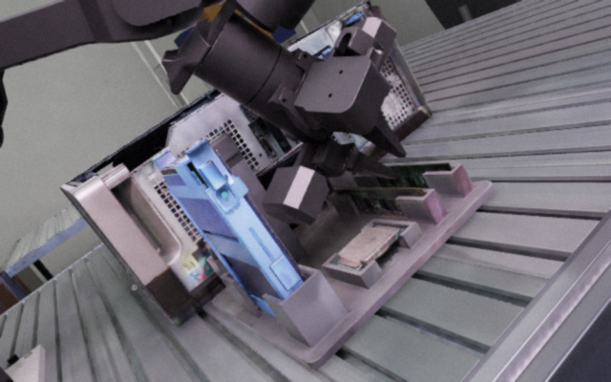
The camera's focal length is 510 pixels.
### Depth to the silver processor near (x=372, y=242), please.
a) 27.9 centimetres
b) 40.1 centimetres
b

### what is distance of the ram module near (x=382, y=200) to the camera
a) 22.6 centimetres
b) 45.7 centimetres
b

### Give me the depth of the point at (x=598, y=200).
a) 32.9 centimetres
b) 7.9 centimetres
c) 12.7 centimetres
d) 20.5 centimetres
a

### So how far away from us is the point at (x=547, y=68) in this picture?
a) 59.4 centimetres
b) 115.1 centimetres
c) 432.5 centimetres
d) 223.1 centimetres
a

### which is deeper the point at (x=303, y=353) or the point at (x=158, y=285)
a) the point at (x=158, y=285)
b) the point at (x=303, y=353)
a

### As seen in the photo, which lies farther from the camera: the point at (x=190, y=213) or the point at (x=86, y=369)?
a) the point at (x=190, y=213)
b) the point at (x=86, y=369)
b

